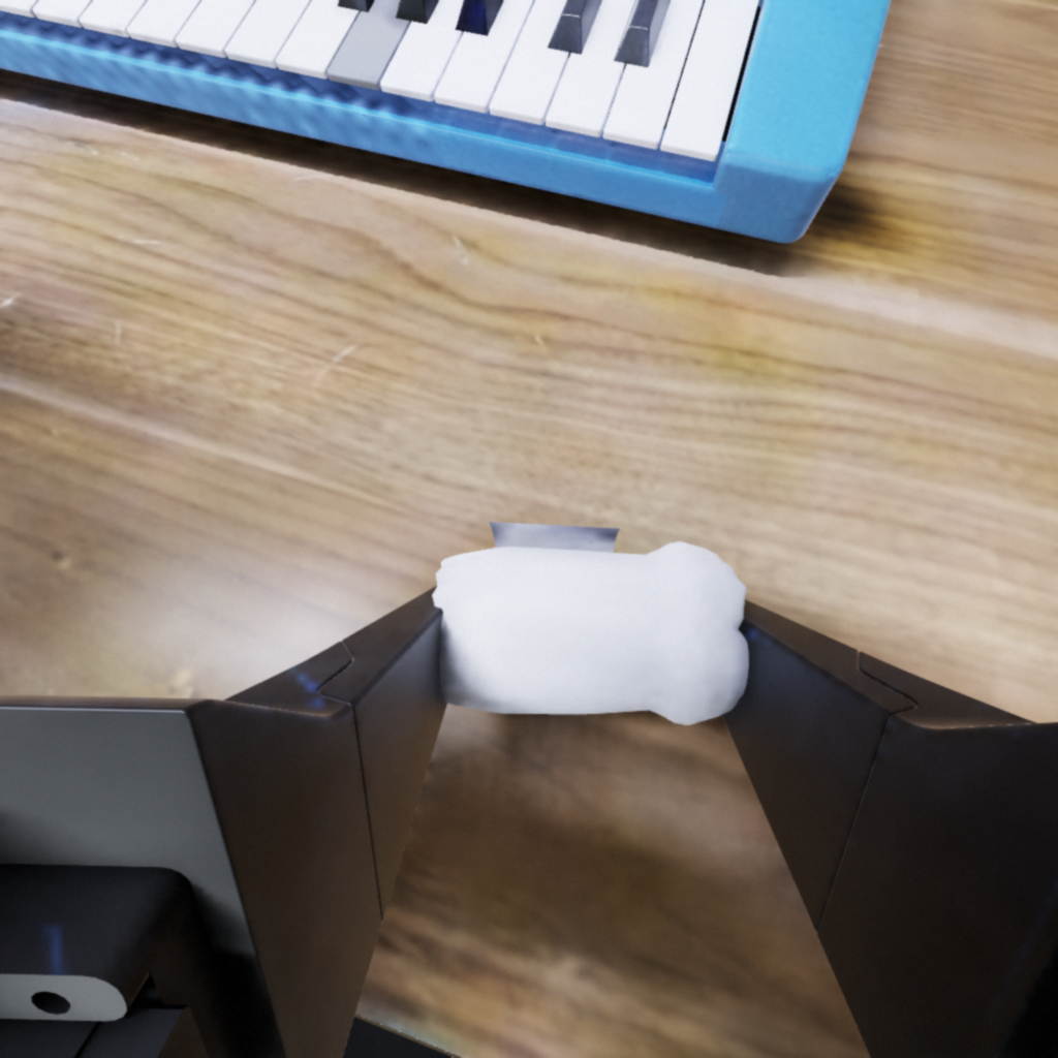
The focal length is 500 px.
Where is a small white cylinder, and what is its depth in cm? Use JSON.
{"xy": [507, 612], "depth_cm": 8.6}
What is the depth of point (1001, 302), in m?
0.158
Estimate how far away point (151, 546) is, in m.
0.135
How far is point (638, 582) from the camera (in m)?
0.089
